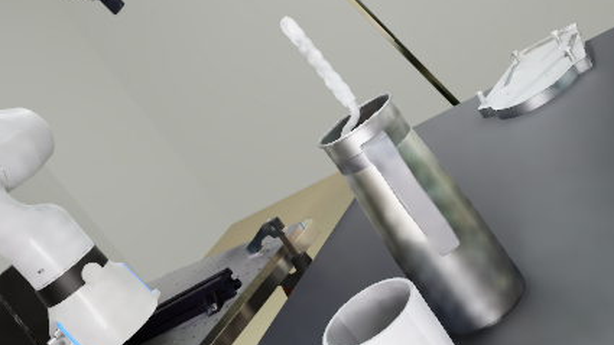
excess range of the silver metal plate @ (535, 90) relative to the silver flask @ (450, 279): 438 mm
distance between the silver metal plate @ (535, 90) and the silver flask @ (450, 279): 541 mm
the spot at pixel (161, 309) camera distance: 1117 mm
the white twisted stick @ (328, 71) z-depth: 654 mm
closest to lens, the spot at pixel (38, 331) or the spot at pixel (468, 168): The spot at pixel (468, 168)
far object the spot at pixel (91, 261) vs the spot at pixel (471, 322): The spot at pixel (91, 261)
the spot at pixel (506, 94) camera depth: 1137 mm
